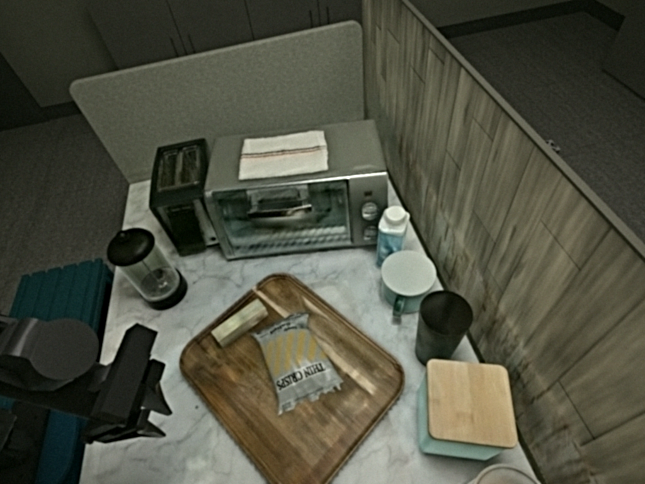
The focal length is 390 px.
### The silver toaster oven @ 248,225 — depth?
I'd estimate 88.7 cm.

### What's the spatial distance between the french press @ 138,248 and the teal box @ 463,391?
They're about 64.9 cm apart.

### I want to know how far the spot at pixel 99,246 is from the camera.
I'd say 202.2 cm.

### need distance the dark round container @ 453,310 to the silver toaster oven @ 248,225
They're about 47.0 cm apart.

